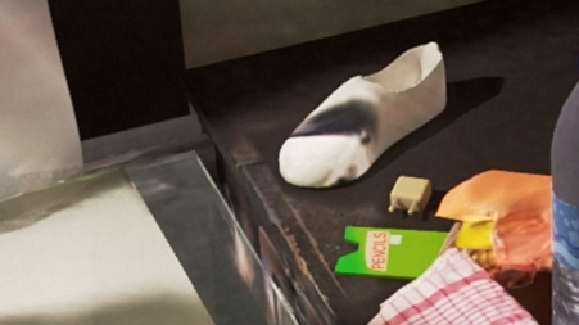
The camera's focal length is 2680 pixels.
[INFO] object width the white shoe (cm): 8
